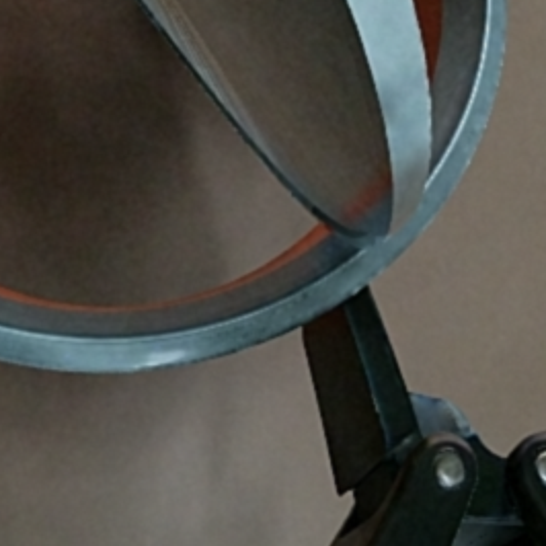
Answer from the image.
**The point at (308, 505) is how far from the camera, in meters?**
The camera is 0.230 m from the point at (308, 505).

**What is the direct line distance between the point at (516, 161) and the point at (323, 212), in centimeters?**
They're about 15.5 cm apart.

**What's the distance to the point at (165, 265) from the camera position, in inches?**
Approximately 7.3 in.

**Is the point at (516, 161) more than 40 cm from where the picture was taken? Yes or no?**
no

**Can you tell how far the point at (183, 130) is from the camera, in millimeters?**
175 mm.

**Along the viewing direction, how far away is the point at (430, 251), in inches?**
I'd say 8.4 in.

